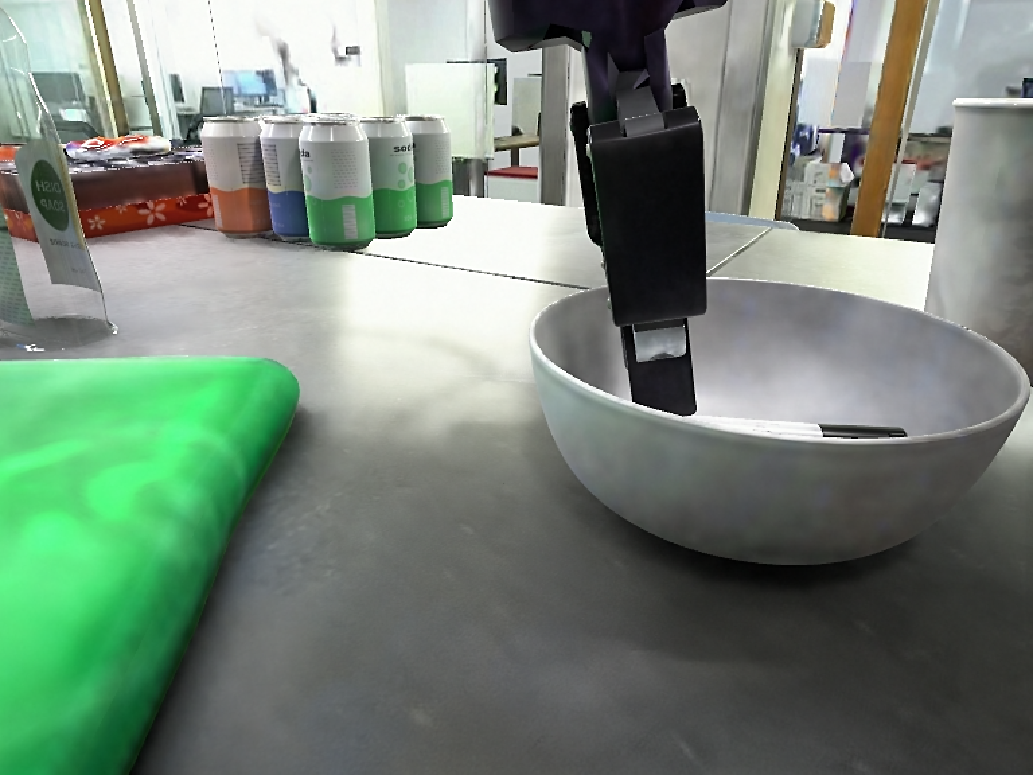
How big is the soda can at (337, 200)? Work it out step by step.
True size: about 12.3 cm
Edges: (331, 119), (342, 251)
Size in the image = sqrt((342 - 331)^2 + (251 - 119)^2) = 132 px
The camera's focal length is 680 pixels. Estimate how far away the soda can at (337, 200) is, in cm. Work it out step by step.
Distance from the camera = focal length * true size / size in the image = 680 * 12.3 / 132 = 63.4 cm
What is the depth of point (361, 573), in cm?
23.5
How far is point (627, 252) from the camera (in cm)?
18.1
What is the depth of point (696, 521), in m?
0.208
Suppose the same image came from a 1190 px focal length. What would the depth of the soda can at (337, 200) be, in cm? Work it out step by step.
Distance from the camera = focal length * true size / size in the image = 1190 * 12.3 / 132 = 110.9 cm
